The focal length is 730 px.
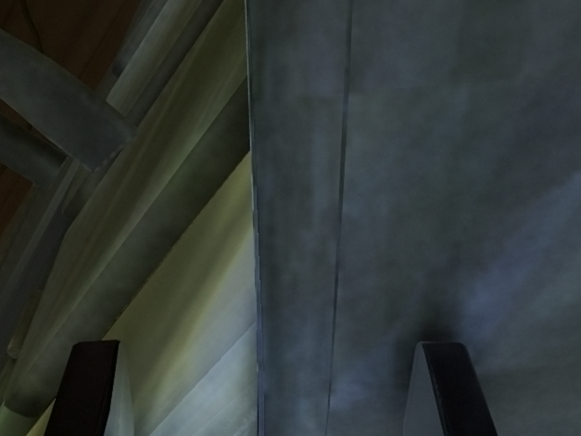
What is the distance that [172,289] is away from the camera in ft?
0.51

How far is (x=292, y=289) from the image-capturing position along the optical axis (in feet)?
0.32

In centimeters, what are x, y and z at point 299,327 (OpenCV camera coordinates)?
(0.1, 1.5, 10.2)

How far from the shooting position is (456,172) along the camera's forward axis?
8.8cm

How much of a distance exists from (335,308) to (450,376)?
1.7 cm

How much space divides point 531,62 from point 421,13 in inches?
0.56

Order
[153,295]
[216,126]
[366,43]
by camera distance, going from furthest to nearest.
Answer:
1. [216,126]
2. [153,295]
3. [366,43]

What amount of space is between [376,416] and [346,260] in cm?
3.6

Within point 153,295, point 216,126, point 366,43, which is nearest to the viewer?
point 366,43

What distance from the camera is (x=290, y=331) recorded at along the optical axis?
102mm

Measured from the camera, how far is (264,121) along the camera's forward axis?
8.0 cm

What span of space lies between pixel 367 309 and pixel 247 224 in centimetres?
3.9

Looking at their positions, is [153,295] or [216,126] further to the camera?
[216,126]

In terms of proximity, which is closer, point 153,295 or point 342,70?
point 342,70

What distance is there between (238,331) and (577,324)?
0.05m

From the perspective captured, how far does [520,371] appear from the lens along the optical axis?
115mm

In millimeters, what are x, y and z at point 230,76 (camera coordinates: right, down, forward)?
(-18, -41, 213)

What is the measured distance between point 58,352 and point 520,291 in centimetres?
20.0

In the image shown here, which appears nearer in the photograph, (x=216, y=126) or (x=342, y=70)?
(x=342, y=70)

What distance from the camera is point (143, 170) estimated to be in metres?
0.26

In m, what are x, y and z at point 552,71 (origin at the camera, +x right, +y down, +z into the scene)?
(0.028, -0.016, 0.080)

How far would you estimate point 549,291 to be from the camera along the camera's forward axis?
104mm

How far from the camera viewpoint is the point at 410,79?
79 millimetres
